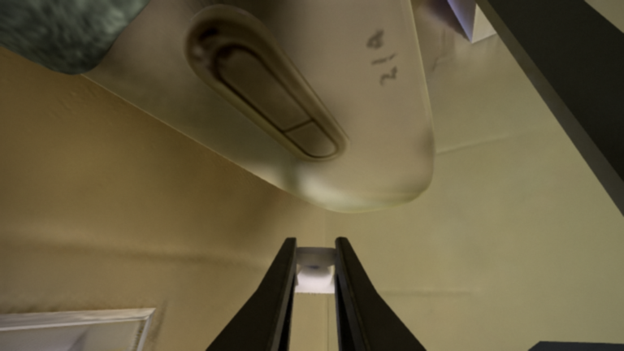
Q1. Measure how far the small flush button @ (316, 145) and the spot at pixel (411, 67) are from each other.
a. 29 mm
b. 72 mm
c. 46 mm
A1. b

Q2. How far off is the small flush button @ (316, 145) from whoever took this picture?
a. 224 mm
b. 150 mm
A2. b

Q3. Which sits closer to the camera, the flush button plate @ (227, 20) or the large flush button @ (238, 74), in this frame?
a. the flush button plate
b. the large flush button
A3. a

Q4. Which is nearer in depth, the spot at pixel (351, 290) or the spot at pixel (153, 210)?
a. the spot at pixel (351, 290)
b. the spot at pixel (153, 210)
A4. a

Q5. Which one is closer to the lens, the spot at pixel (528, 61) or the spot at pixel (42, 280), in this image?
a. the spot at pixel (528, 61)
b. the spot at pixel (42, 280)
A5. b

